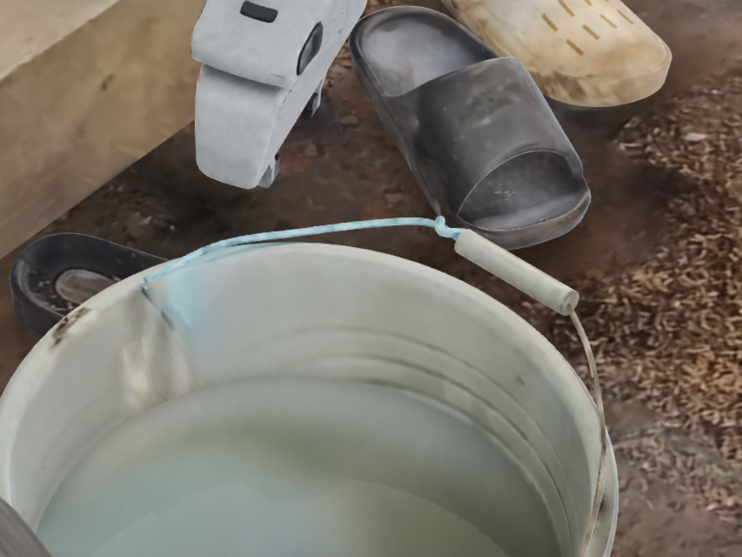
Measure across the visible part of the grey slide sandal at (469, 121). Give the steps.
Physical size: about 10.7 cm
Edges: (405, 159), (535, 83)
Size in the image = sqrt((535 - 405)^2 + (159 - 83)^2) = 151 px
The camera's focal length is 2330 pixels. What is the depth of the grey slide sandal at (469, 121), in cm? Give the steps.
Depth = focal length * physical size / size in the image = 2330 * 10.7 / 151 = 165.1 cm
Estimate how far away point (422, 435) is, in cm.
130.9
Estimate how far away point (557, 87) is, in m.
1.717
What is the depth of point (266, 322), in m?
1.313
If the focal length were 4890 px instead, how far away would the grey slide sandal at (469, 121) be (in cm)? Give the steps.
Depth = focal length * physical size / size in the image = 4890 * 10.7 / 151 = 346.5 cm
